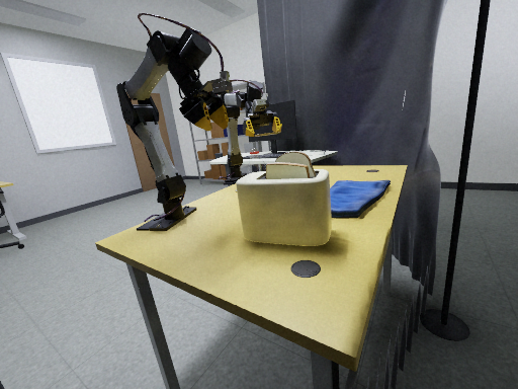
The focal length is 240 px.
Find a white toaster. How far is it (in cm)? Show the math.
Location: (305, 217)
Edges: (240, 210), (330, 207)
Size in pixels = √((330 - 240)² + (210 - 207)²) = 90 px
Physical size ≈ 21.7 cm
Distance from the camera = focal length · physical size / size in pixels = 240 · 21.7 / 90 = 57.9 cm
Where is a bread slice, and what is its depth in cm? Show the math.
Location: (287, 172)
Edges: (266, 170), (308, 170)
Size in pixels = 308 - 266 = 42 px
Physical size ≈ 9.8 cm
Distance from the camera = focal length · physical size / size in pixels = 240 · 9.8 / 42 = 56.0 cm
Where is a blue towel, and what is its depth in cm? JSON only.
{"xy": [356, 192], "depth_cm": 82.2}
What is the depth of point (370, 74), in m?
1.590
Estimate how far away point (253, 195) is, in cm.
55.7
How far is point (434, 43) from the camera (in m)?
1.178
